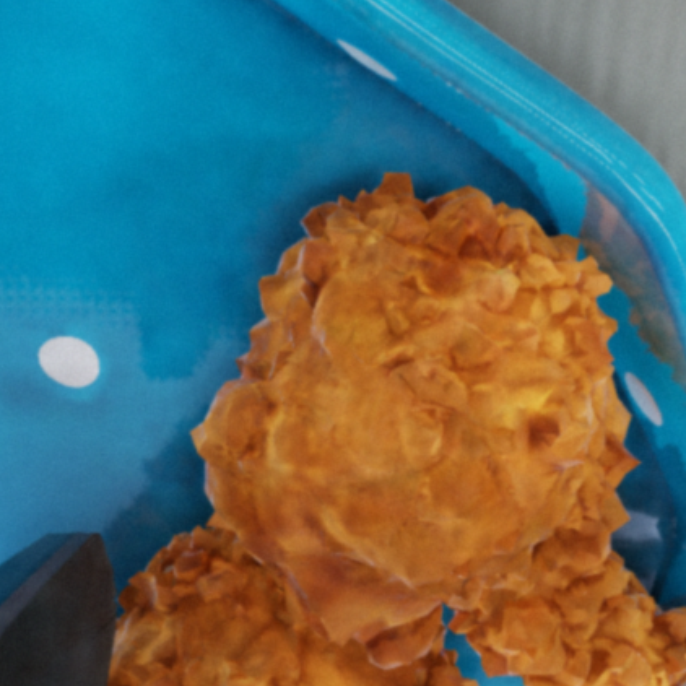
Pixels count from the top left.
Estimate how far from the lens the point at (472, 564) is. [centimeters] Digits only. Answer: 14.1
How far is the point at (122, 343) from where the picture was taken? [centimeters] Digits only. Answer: 17.0
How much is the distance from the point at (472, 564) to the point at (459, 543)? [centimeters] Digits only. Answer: 0.3
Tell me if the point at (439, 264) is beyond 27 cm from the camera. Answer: no
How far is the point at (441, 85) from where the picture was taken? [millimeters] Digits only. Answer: 135
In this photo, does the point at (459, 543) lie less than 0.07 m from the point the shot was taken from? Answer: no
